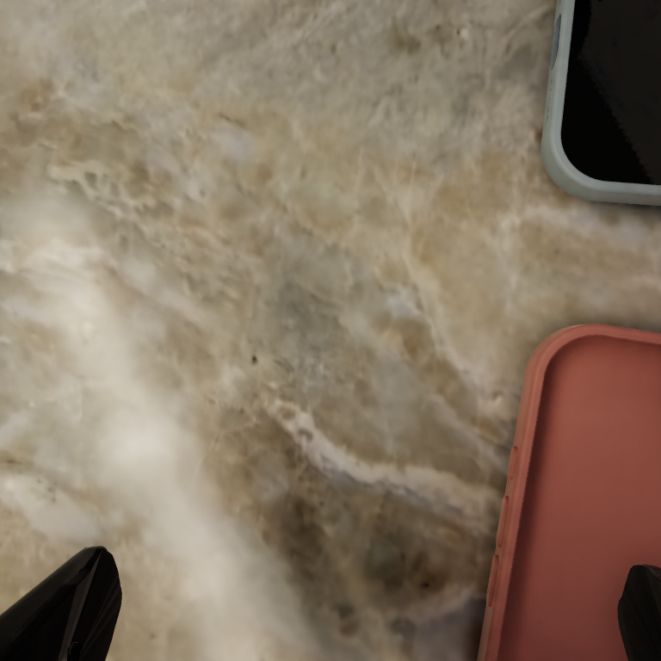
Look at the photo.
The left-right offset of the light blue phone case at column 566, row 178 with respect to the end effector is 47 millimetres to the right.
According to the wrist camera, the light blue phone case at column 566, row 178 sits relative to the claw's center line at 53 millimetres up.
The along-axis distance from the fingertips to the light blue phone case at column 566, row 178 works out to 73 millimetres.
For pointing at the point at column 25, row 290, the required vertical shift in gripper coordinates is up.
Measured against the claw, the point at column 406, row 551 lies right.
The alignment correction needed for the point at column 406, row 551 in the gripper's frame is 12 millimetres to the right and 32 millimetres down.
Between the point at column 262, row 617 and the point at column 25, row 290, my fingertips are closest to the point at column 262, row 617.
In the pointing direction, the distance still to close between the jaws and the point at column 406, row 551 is 33 millimetres.
